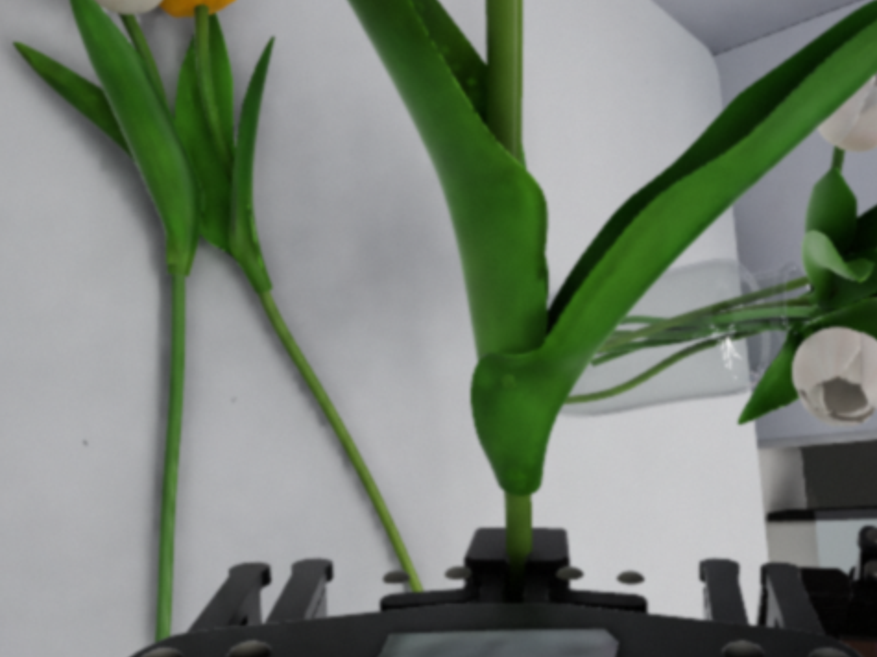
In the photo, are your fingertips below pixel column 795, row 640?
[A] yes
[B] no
B
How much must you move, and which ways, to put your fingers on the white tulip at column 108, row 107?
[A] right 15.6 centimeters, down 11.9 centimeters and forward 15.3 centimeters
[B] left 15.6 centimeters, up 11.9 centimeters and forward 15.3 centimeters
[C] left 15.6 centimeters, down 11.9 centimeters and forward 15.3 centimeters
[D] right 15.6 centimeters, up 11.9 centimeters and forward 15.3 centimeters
B
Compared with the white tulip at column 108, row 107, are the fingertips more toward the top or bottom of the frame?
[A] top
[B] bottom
B
